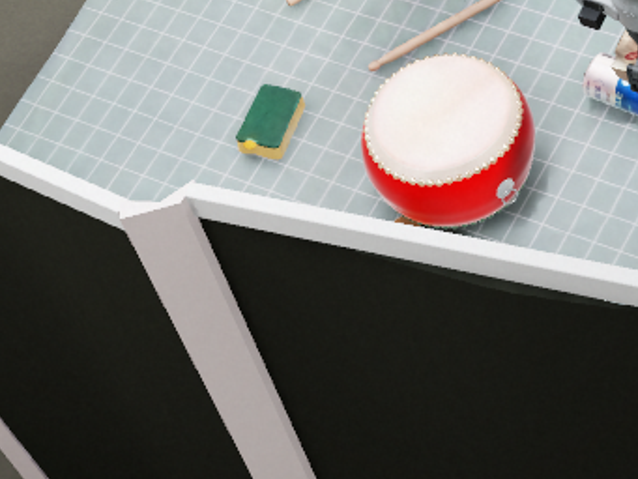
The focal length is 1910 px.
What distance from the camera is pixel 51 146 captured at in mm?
2881

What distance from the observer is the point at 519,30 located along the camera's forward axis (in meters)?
2.824

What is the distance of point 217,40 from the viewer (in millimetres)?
2931

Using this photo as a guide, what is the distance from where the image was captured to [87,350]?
1918 mm

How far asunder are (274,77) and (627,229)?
1.975 feet

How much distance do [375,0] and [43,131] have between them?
540mm

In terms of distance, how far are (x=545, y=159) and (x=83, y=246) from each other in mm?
1196

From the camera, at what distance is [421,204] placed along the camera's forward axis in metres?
2.585

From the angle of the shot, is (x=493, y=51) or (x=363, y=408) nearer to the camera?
(x=363, y=408)

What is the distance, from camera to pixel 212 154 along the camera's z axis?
281.3cm

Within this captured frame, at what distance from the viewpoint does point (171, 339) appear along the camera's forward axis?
5.533 ft

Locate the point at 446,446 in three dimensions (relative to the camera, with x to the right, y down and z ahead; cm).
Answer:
(11.5, 18.7, 172.5)

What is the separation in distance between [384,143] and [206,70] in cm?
42.2

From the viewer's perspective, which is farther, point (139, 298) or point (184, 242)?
point (139, 298)

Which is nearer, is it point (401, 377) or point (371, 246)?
point (371, 246)

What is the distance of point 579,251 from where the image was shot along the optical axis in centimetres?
259.5

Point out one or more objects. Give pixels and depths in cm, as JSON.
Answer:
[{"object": "wooden drumstick", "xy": [468, 14], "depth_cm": 284.1}, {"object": "red drum", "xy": [481, 143], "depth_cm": 255.7}]

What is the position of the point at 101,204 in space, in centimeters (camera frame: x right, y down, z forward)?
(-17.0, -2.7, 150.3)
